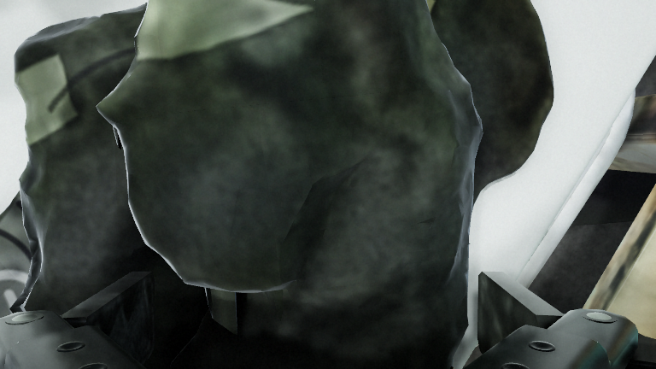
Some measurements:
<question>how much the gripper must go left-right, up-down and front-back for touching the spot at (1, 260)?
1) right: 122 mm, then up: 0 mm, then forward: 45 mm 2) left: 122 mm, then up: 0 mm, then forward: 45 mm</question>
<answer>2</answer>
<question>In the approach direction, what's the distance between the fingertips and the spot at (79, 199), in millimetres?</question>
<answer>8 mm</answer>
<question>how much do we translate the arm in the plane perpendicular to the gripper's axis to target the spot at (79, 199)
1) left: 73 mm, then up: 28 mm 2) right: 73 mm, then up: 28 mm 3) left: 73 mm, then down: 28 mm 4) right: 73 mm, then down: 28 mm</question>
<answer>1</answer>
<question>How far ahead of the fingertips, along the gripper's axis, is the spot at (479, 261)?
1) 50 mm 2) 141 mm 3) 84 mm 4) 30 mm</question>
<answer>1</answer>
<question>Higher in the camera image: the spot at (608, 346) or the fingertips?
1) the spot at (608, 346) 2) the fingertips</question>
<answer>2</answer>
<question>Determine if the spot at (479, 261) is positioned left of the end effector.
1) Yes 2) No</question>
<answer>2</answer>
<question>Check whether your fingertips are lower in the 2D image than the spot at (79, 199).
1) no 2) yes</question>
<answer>2</answer>
